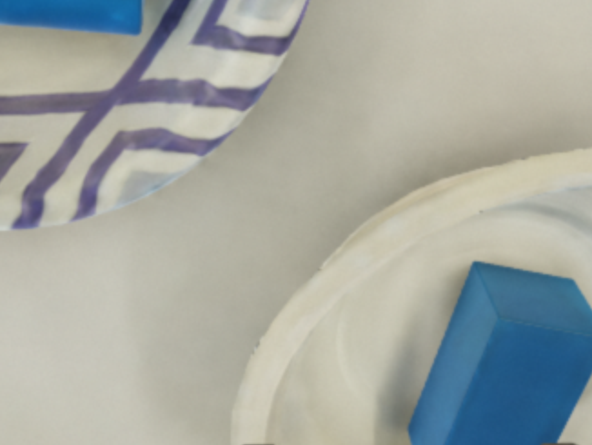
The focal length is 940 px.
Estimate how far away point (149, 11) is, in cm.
21.6
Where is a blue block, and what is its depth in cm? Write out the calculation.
Position in the image: (518, 398)
Opposite edges: (434, 361), (571, 415)
Size in the image = √((571 − 434)² + (415 − 361)²) = 147 px
Real size ≈ 4.0 cm
Distance from the camera = focal length × real size / size in the image = 940 × 4.0 / 147 = 25.6 cm
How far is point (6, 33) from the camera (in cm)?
22.4
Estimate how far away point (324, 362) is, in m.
0.27
